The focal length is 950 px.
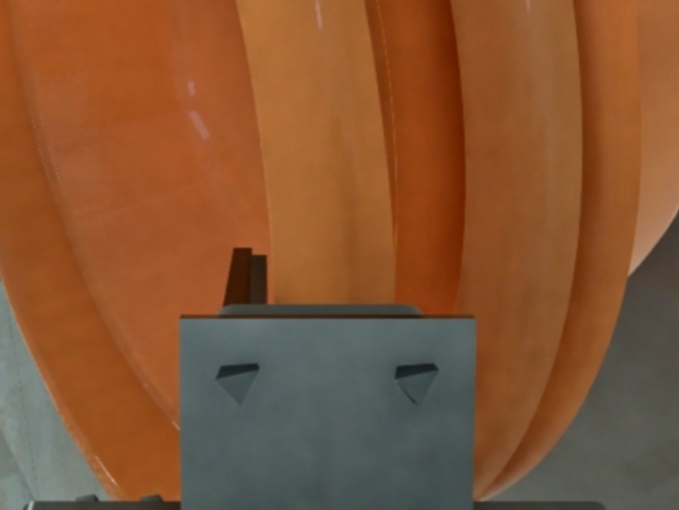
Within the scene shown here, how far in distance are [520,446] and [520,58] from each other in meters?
0.105

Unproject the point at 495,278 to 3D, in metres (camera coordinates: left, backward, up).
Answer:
(-0.032, -0.201, -0.005)

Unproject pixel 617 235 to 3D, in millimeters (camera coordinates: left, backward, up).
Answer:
(-58, -203, 4)

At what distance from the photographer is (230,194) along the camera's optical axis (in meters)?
0.413

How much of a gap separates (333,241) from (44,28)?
0.275 meters

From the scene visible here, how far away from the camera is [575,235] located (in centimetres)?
19.4

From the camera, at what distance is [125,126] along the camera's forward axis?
409mm

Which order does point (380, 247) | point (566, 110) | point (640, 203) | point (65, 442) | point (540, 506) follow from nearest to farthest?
point (540, 506) → point (380, 247) → point (566, 110) → point (640, 203) → point (65, 442)

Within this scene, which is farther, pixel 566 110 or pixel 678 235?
pixel 678 235

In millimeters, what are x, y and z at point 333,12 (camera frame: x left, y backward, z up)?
(1, -151, 38)

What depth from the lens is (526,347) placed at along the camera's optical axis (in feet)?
0.673

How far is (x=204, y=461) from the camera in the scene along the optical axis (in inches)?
3.45

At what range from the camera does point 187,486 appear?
0.088 m

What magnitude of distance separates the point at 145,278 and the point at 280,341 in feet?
1.038

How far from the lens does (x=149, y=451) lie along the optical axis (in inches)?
13.22

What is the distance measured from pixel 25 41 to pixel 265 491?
1.130ft

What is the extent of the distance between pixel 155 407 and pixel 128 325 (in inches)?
1.66

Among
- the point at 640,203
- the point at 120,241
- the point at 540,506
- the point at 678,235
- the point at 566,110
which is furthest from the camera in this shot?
the point at 120,241

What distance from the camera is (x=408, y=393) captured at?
8.6 centimetres

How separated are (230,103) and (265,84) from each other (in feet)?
0.847

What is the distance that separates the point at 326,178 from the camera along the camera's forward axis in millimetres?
158

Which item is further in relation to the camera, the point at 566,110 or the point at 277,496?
the point at 566,110

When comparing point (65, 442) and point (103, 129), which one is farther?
point (65, 442)
